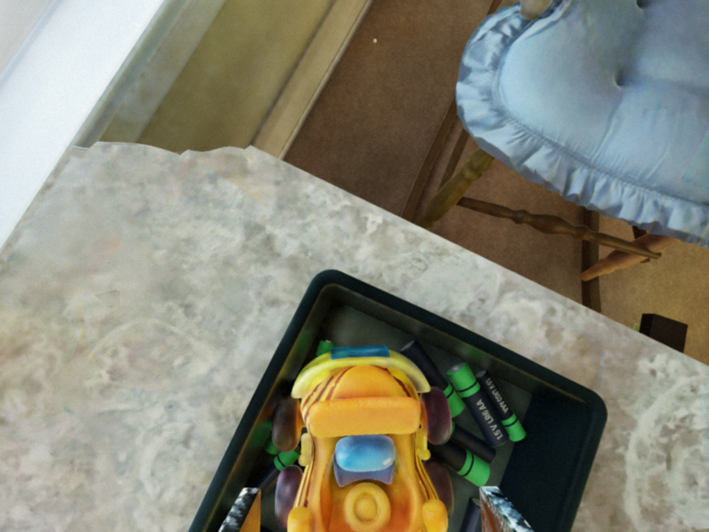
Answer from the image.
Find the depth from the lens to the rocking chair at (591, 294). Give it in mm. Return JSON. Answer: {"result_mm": 740}
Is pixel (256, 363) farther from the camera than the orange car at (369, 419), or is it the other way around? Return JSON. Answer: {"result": "pixel (256, 363)"}
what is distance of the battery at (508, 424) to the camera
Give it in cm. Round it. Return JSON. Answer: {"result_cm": 20}
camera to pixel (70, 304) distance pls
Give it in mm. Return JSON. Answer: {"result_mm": 227}
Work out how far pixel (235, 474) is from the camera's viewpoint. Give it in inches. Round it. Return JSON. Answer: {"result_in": 7}
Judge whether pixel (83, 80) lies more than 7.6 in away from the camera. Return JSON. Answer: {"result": true}
